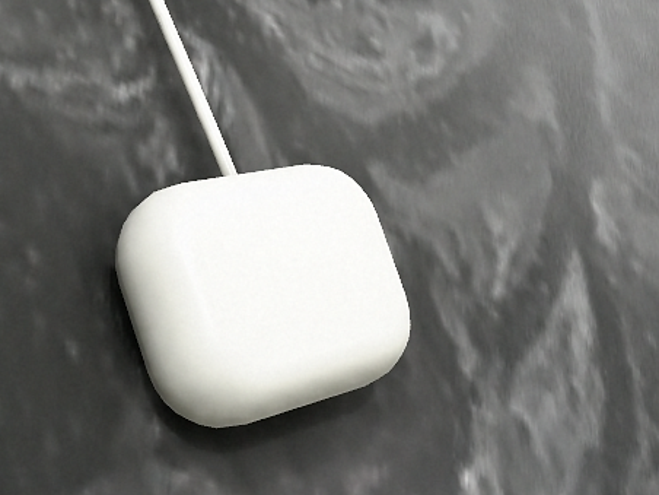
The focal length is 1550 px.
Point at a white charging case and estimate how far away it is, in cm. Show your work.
Position in the image: (225, 335)
Opposite edges: (226, 176), (299, 407)
Apparent span = √((299 - 226)² + (407 - 176)²) = 242 px
Real span ≈ 4.3 cm
Distance from the camera = focal length × real span / apparent span = 1550 × 4.3 / 242 = 27.5 cm
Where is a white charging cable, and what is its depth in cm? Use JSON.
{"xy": [174, 40], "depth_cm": 30.0}
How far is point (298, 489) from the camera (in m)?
0.292
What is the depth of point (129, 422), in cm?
27.1
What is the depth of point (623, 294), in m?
0.388
